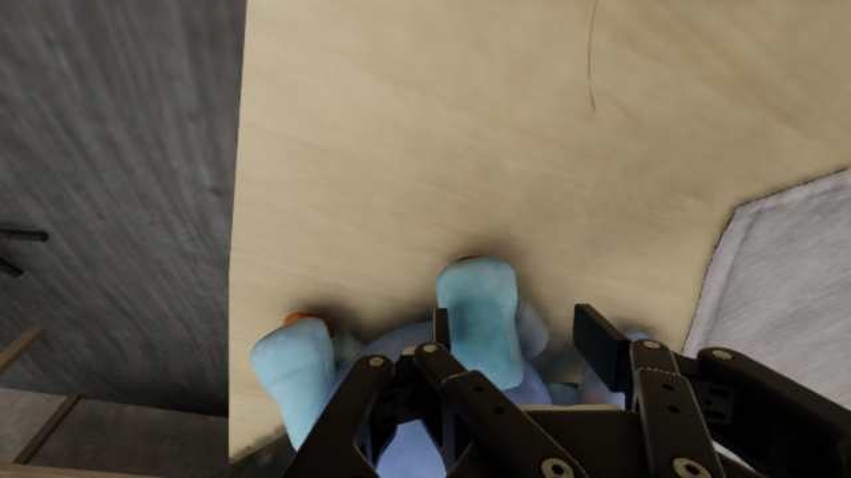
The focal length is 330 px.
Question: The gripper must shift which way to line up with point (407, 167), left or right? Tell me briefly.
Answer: Going by the photo, left.

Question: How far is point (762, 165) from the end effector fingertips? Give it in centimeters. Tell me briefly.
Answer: Looks like 14 centimeters.

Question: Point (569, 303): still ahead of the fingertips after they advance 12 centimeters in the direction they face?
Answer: no

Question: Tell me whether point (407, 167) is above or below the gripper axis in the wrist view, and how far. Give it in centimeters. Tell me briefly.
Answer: Approximately 7 centimeters up.

